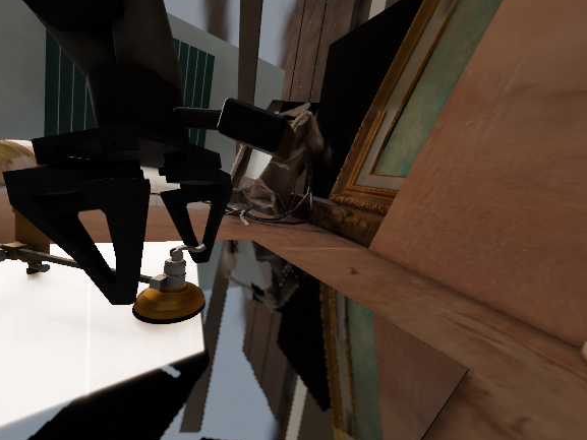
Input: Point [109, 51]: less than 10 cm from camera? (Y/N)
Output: N
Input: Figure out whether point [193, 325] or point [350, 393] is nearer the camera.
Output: point [350, 393]
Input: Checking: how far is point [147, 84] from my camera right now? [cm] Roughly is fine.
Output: 15 cm
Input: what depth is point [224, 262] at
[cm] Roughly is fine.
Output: 30 cm
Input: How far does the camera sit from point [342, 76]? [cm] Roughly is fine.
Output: 100 cm
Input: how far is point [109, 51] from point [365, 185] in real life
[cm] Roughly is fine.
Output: 60 cm
